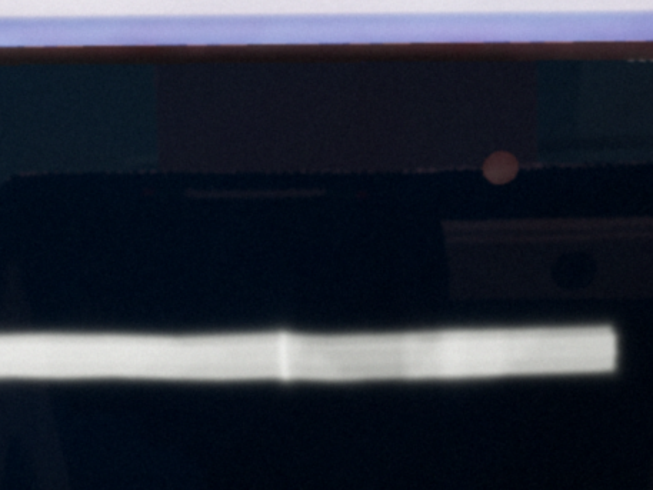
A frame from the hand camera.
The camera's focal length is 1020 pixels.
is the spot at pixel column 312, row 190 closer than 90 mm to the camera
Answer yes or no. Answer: Yes.
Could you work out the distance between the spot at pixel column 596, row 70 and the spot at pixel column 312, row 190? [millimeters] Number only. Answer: 15
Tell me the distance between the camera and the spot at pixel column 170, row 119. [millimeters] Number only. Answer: 50
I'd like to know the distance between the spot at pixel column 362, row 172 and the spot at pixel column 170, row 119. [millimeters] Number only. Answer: 10
